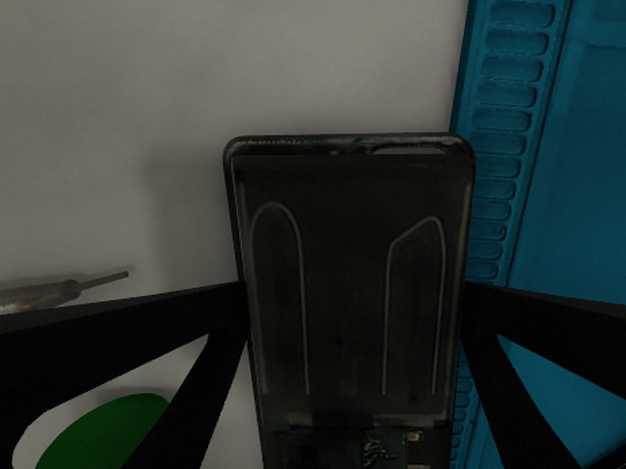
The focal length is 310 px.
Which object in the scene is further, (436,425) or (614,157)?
(436,425)

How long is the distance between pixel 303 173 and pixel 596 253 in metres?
0.09

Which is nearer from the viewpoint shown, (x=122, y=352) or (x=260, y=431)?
(x=122, y=352)

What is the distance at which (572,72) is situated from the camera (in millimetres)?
69

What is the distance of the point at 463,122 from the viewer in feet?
0.25

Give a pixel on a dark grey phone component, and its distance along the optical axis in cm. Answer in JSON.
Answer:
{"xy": [383, 449], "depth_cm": 11.0}

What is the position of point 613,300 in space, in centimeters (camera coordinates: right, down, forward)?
(9.7, 2.2, 8.6)

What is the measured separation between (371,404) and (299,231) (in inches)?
2.41

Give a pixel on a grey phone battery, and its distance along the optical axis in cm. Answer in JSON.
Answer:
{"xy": [322, 310], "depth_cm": 9.0}

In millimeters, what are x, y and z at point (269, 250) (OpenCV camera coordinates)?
(-11, 4, 87)

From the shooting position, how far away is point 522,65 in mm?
71

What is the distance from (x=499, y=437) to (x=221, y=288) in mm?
71

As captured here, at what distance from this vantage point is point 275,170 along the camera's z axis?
8.0cm

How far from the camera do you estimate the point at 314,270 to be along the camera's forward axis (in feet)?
0.28

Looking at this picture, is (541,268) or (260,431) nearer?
(541,268)

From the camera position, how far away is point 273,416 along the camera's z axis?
0.10m

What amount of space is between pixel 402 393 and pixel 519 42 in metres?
0.11

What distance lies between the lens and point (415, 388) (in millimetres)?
94

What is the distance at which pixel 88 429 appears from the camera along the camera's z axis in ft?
0.37
